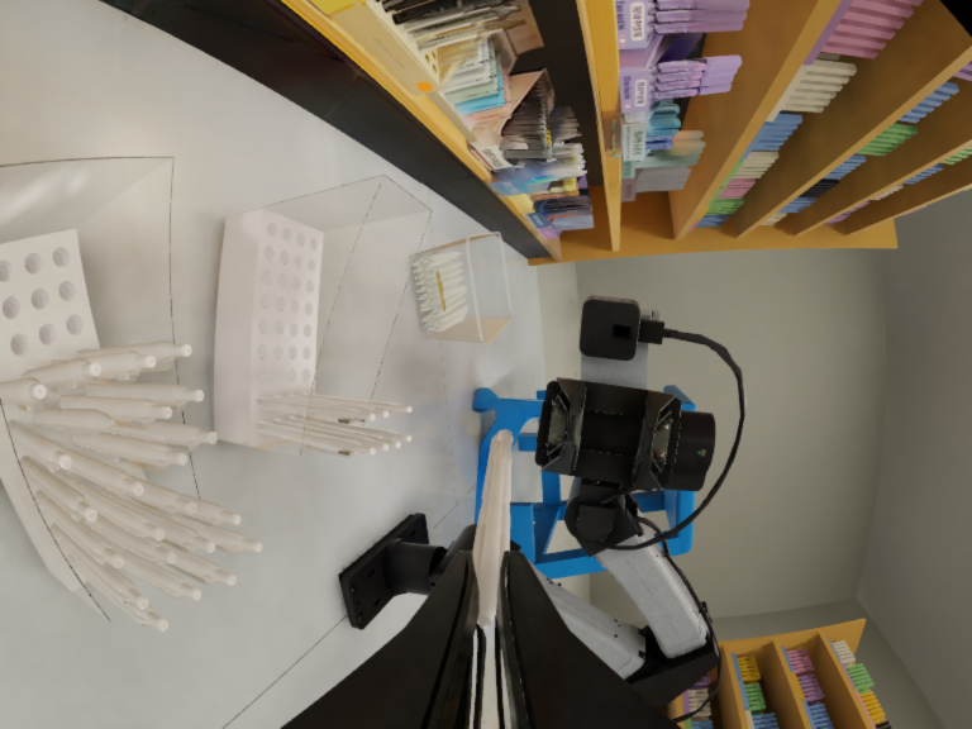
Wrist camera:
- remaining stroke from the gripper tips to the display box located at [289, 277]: 19.9 centimeters.
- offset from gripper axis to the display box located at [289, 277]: 12.9 centimeters to the left, then 4.0 centimeters up.
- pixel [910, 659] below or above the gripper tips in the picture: Below.
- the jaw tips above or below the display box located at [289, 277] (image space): Below.
